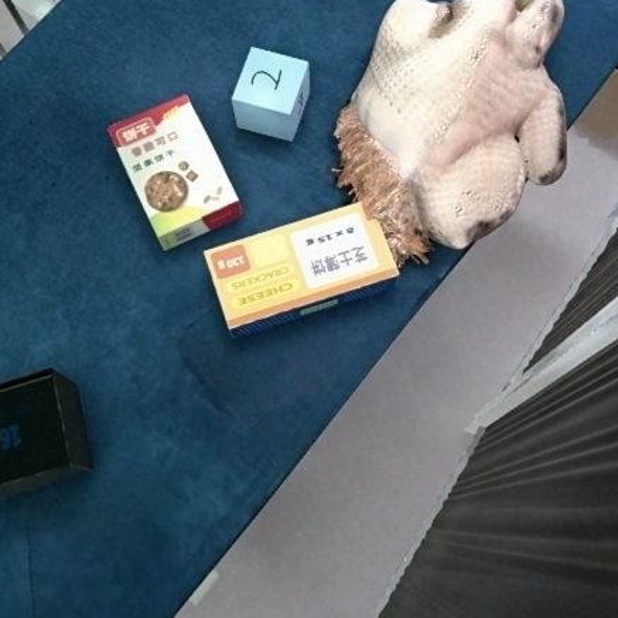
[request] distance from the cookie box at (184,210) to the spot at pixel (506,198)? No need to be exact.
[reply] 36 centimetres.
[request] Quick one: depth of the black box at (23,423)? No need to be exact.
[reply] 81 centimetres.
[request] How far into the scene is the light blue number cube at (272,92), counting from the camera? No need to be exact.
[reply] 92 centimetres.
[request] Measure the black box at (23,423) to the light blue number cube at (272,92), straight line. No need to be exact.
[reply] 45 centimetres.
[request] Compute the depth of the cookie box at (184,210) in camera coordinates. No need to be exact.
[reply] 91 centimetres.
[request] How far is it from the spot at pixel (529,81) over to the spot at pixel (389,256)? No need to be exact.
[reply] 25 centimetres.
